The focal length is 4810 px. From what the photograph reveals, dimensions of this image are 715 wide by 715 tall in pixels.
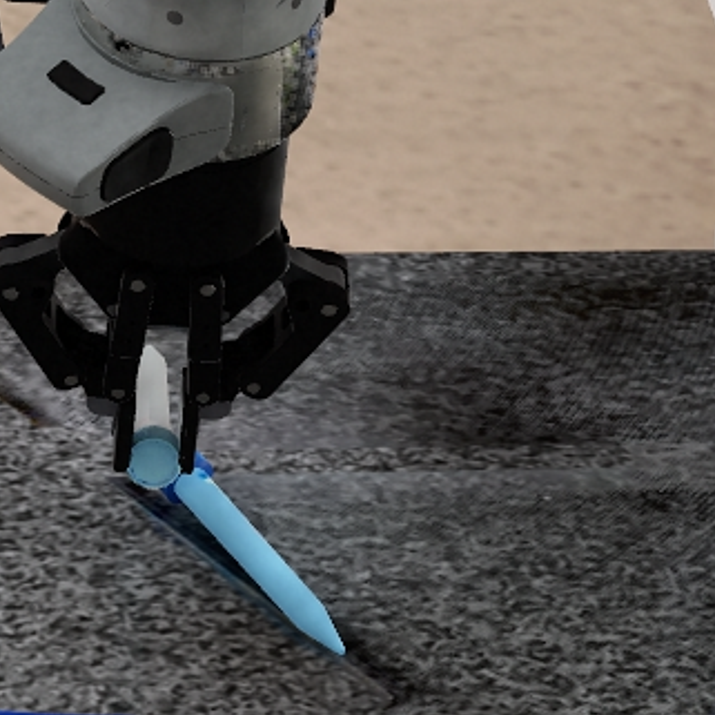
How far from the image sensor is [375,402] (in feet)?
6.558

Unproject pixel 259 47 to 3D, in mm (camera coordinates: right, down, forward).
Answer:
(-33, -106, 1643)

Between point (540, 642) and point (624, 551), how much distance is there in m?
0.073

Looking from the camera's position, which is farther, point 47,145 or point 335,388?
point 335,388

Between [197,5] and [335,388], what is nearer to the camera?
[197,5]

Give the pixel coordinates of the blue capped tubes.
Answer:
(212, 513)

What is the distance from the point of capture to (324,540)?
1.918m

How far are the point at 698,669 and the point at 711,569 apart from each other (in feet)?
0.217

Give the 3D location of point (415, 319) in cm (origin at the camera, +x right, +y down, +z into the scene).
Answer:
(2.5, -1.6, 205.1)

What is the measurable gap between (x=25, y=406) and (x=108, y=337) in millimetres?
187

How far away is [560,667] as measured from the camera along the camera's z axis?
186.6 cm

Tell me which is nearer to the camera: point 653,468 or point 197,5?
point 197,5

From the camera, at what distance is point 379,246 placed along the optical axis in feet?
12.494

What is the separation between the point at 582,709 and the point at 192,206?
0.283 metres

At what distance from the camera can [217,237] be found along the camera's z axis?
1704 millimetres

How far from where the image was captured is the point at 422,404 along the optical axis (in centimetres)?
200.1

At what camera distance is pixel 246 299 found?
1757 millimetres

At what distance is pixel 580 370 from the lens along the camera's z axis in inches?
80.01
